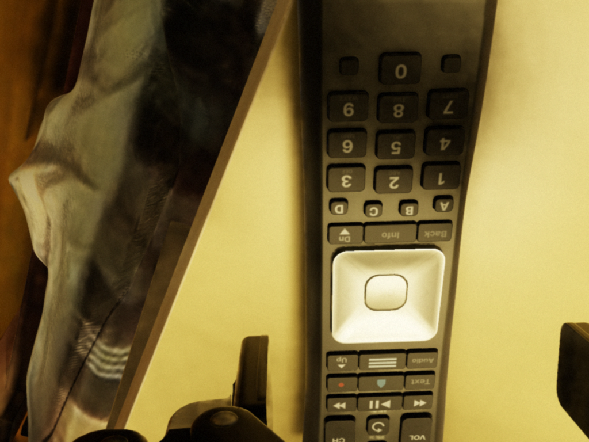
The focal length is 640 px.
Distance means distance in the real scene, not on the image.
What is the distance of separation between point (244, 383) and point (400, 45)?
0.089 meters

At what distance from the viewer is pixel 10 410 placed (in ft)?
3.452

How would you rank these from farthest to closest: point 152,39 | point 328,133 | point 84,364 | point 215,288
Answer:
point 84,364
point 152,39
point 215,288
point 328,133

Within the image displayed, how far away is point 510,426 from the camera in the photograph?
0.257 metres

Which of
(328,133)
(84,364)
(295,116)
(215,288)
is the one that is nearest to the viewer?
(328,133)

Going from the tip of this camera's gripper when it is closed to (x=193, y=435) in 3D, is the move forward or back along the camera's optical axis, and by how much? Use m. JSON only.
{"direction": "back", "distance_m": 0.057}

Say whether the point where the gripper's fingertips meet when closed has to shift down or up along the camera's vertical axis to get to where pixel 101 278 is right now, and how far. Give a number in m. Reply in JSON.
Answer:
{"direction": "down", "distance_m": 0.032}

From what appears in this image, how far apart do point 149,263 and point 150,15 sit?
0.283 metres

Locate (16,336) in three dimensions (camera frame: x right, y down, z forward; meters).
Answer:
(-0.447, 0.186, 1.030)

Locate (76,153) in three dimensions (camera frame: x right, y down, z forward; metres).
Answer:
(-0.233, -0.072, 0.686)

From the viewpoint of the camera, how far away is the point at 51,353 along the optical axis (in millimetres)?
808

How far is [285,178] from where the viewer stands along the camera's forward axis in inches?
7.90

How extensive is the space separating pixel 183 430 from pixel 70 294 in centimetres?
67.7

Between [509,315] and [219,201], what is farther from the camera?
[509,315]

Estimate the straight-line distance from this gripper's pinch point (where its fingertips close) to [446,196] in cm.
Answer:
4.4

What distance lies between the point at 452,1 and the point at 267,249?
9.8 centimetres

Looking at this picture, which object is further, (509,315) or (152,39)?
(152,39)

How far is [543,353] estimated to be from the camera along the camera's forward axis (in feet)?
0.783

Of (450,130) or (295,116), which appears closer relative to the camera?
(450,130)

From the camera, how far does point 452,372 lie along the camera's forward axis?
242 mm

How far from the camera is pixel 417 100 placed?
0.163m

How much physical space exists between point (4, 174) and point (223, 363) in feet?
4.208

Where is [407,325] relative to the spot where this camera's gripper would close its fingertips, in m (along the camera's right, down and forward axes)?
(0.005, -0.001, 0.032)

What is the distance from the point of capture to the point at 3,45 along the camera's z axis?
1.234 m

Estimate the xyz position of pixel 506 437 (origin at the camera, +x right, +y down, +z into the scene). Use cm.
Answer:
(8.6, 8.8, 26.0)

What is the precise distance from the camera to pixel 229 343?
23.2cm

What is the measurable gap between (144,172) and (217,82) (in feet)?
0.415
